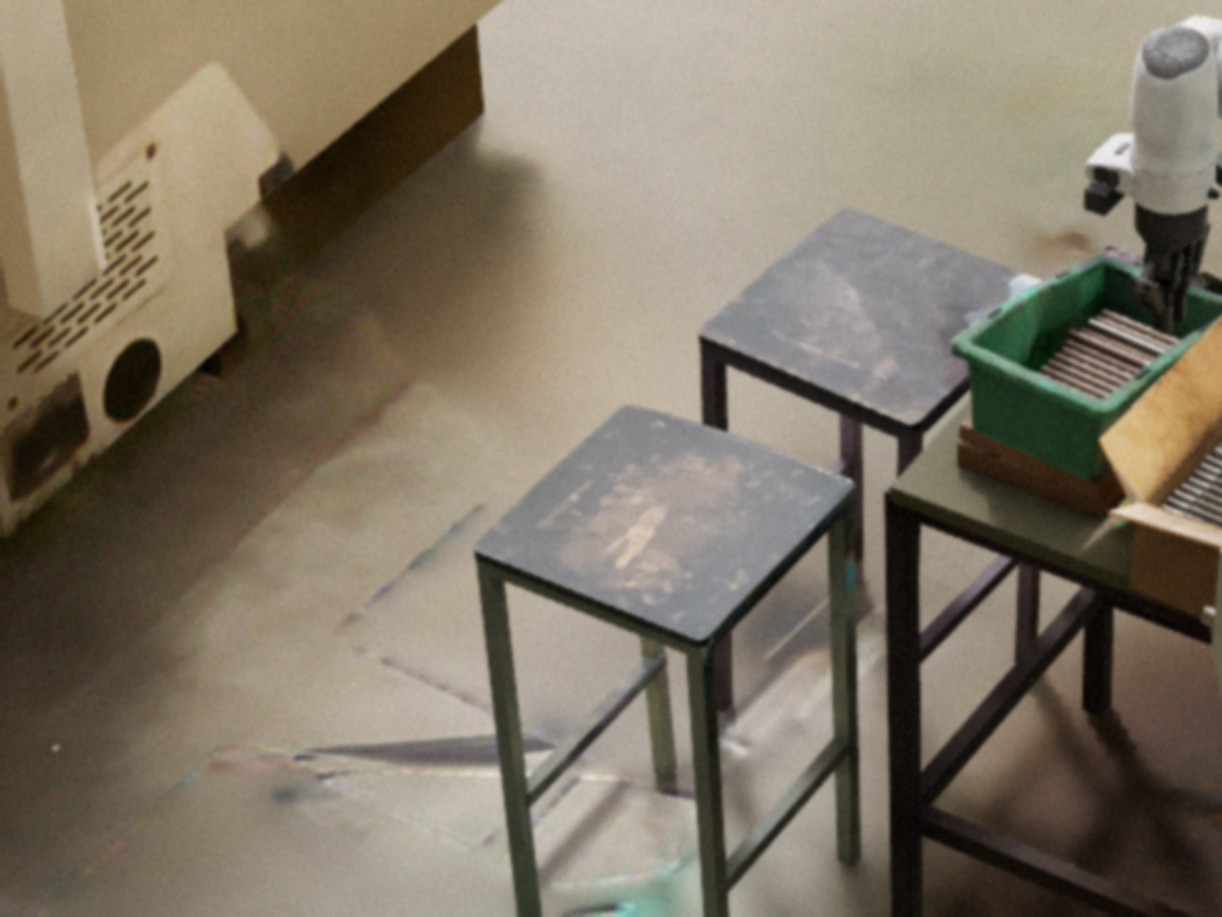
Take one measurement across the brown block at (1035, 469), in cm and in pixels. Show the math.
True size ≈ 18.2 cm
Opposite edges: (958, 443), (1117, 498)
Apparent size = √((1117 − 958)² + (498 − 443)²) = 168 px
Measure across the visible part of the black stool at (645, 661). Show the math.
True size ≈ 42.9 cm
Opposite edges: (488, 664), (856, 657)
Apparent size = √((856 − 488)² + (664 − 657)²) = 368 px
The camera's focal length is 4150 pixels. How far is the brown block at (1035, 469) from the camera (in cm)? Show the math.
Depth = focal length × true size ÷ apparent size = 4150 × 18.2 ÷ 168 = 449.6 cm
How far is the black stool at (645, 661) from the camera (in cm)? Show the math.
Depth = focal length × true size ÷ apparent size = 4150 × 42.9 ÷ 368 = 483.8 cm
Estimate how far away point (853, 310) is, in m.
4.87
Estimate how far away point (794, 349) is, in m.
4.81
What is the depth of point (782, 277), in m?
4.92
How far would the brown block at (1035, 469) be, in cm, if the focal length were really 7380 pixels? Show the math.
Depth = focal length × true size ÷ apparent size = 7380 × 18.2 ÷ 168 = 799.5 cm
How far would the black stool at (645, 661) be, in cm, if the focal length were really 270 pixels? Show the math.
Depth = focal length × true size ÷ apparent size = 270 × 42.9 ÷ 368 = 31.5 cm
